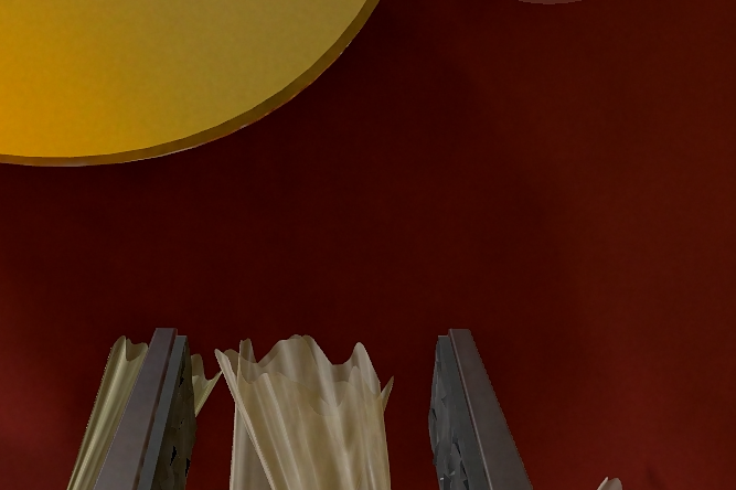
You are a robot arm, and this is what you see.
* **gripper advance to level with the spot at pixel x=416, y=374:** 3.5 cm
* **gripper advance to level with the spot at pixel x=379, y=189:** 5.5 cm
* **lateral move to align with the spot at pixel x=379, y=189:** Right: 1.6 cm
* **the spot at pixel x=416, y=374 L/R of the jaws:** Right
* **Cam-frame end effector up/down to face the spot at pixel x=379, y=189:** Up
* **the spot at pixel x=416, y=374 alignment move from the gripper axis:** Right: 2.6 cm / down: 2.6 cm
